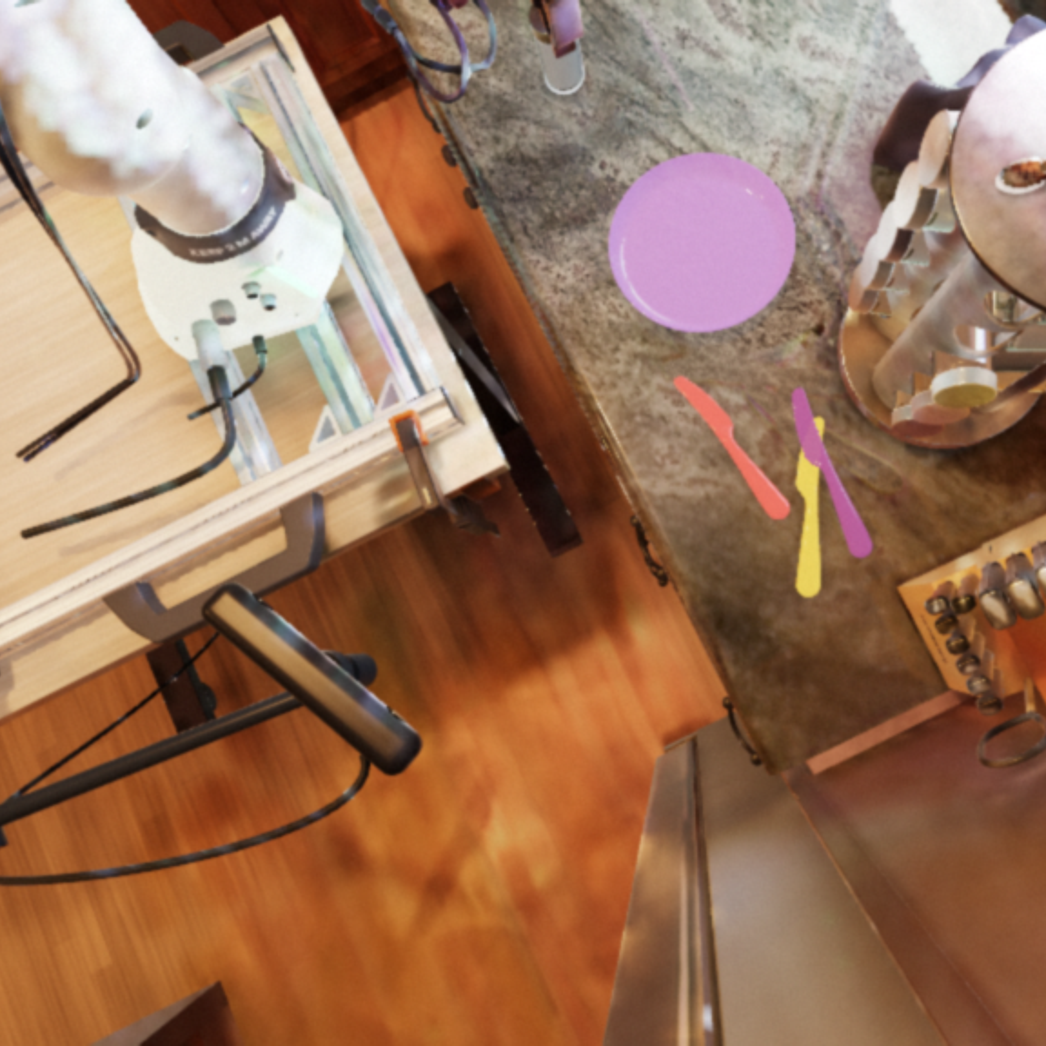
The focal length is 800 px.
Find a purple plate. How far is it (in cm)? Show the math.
Position in the image: (701, 242)
Edges: (635, 308), (768, 176)
Size in the image = √((768 - 635)² + (308 - 176)²) = 187 px
Actual size ≈ 18.5 cm
Distance from the camera = focal length × actual size / size in the image = 800 × 18.5 / 187 = 79.1 cm
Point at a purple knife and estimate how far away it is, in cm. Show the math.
Position in the image: (839, 498)
Edges: (791, 395), (864, 557)
Size in the image = √((864 - 791)² + (557 - 395)²) = 178 px
Actual size ≈ 17.1 cm
Distance from the camera = focal length × actual size / size in the image = 800 × 17.1 / 178 = 76.9 cm
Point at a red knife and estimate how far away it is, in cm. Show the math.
Position in the image: (765, 487)
Edges: (685, 377), (785, 517)
Size in the image = √((785 - 685)² + (517 - 377)²) = 172 px
Actual size ≈ 17.1 cm
Distance from the camera = focal length × actual size / size in the image = 800 × 17.1 / 172 = 79.5 cm
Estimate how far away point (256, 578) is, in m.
0.835
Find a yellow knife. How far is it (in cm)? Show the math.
Position in the image: (809, 480)
Edges: (808, 459), (808, 597)
Size in the image = 597 - 459 = 138 px
Actual size ≈ 13.4 cm
Distance from the camera = focal length × actual size / size in the image = 800 × 13.4 / 138 = 77.7 cm
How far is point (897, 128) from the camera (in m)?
0.756
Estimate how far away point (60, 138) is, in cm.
47.2
